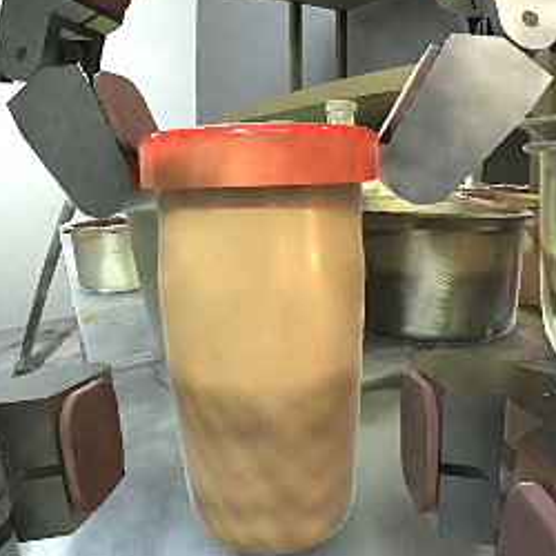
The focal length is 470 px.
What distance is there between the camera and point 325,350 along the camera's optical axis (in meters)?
0.118

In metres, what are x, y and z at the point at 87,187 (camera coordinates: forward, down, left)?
(0.126, -0.027, 0.055)

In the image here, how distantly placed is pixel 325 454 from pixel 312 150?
0.083 metres

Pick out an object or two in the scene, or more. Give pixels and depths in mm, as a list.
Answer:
- jar [290,296]: 110 mm

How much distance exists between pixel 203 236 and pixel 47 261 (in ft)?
5.946

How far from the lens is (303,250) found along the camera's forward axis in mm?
110

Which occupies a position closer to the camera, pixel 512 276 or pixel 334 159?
pixel 334 159

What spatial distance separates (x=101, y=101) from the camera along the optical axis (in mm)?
120

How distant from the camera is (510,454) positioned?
7.2cm

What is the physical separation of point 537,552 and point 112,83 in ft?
0.481

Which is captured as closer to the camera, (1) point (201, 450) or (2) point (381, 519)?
(1) point (201, 450)

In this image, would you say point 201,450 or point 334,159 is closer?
point 334,159

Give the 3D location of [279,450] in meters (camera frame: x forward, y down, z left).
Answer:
(0.120, 0.047, 0.000)

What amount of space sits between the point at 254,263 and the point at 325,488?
0.073 meters

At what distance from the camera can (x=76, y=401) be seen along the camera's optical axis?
9.7 cm

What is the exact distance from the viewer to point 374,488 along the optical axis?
0.176 metres

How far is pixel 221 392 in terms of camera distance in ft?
0.385

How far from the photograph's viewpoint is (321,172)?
0.103 metres
